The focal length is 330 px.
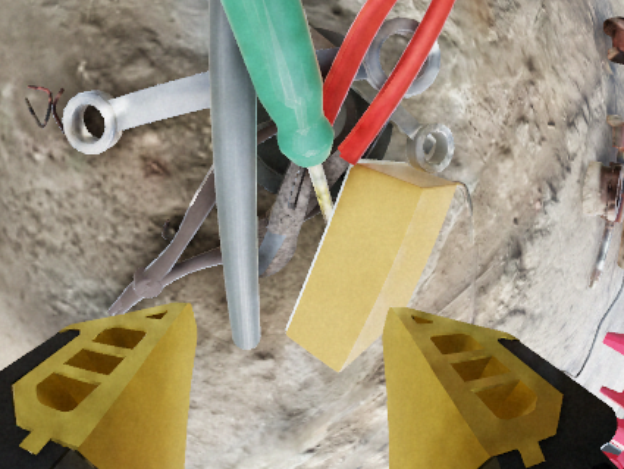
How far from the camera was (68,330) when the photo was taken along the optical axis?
0.202 ft

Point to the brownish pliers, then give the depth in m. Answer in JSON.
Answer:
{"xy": [147, 285], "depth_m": 0.221}

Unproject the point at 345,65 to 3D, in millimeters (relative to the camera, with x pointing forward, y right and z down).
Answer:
(163, 19, -90)

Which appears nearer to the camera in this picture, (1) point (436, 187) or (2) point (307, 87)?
(2) point (307, 87)

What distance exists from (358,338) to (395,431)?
0.134 metres

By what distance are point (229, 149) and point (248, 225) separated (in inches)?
1.95

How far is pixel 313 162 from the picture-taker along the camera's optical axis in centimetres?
17.0

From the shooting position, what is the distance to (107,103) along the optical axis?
0.559 feet

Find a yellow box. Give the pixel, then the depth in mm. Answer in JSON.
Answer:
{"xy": [336, 319], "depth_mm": 213}

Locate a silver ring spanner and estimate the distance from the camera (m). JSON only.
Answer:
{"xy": [75, 131], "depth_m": 0.177}

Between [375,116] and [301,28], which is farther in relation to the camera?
[375,116]

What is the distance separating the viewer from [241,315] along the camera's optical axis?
0.233 metres

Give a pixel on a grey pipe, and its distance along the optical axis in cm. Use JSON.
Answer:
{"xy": [240, 228], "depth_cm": 19.0}

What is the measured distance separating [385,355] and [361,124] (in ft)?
0.457

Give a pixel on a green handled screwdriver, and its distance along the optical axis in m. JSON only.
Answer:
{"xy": [270, 0], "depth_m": 0.100}

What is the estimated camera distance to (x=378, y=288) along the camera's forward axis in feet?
0.647

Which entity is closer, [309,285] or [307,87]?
[307,87]

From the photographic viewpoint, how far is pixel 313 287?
0.730 feet

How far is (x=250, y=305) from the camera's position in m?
0.230

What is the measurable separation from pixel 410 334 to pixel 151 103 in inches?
7.48

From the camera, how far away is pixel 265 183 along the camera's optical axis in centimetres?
22.1

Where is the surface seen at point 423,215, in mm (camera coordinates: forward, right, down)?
(206, 72, -11)

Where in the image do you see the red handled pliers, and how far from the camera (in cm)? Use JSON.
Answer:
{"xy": [425, 43], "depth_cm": 16.2}
